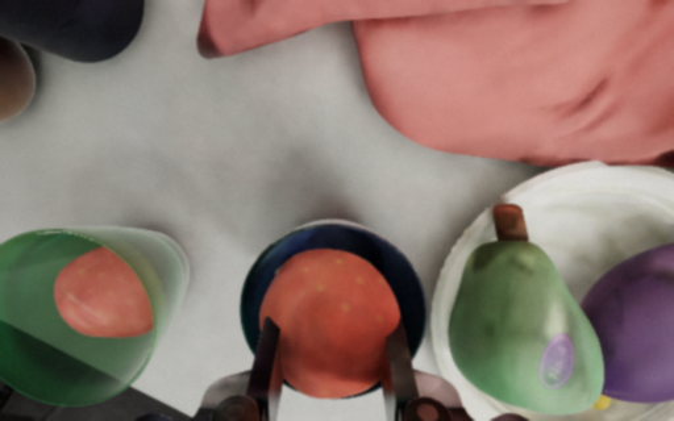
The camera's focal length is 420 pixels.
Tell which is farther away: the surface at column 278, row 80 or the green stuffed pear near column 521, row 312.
the surface at column 278, row 80
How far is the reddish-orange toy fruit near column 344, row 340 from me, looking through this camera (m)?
~0.131 metres
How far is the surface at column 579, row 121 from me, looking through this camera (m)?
~0.210 metres
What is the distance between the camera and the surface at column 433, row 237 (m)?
~0.250 metres
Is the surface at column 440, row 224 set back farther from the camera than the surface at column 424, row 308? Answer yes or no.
yes
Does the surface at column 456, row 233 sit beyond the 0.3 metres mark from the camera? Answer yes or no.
no
